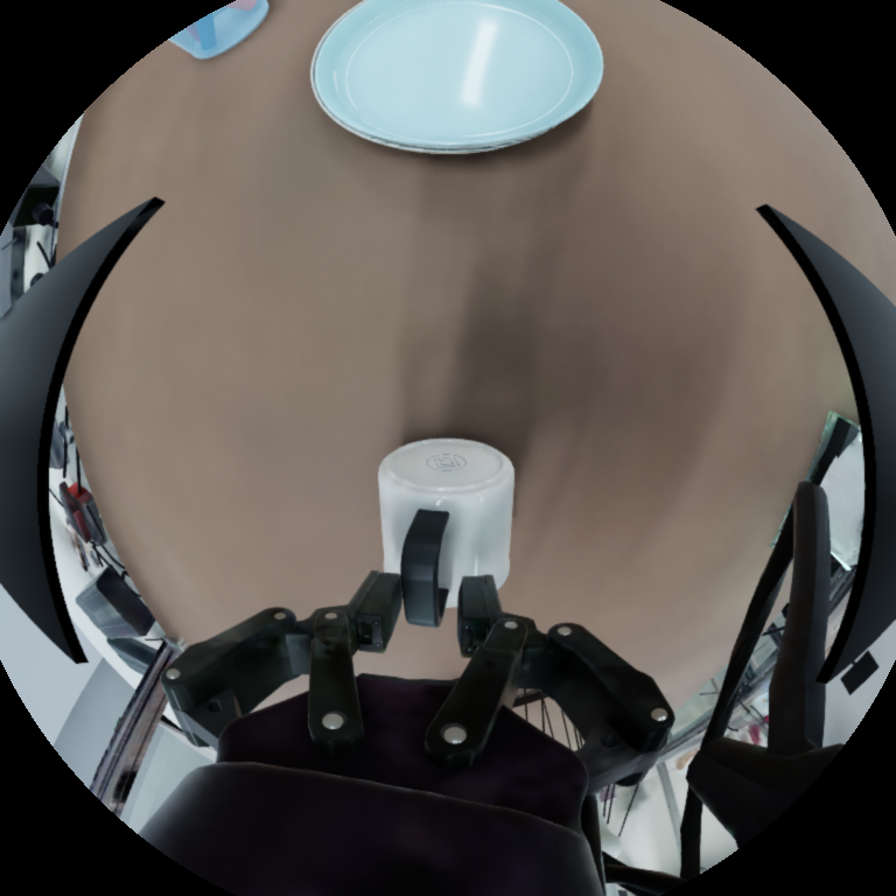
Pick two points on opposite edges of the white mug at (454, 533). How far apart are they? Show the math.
Actual size ~ 7.9 cm
Endpoints: (382, 533), (510, 533)
Apparent size = 510 - 382 = 128 px
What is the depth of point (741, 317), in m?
0.198
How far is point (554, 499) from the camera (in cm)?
27.1
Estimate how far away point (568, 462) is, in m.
0.257
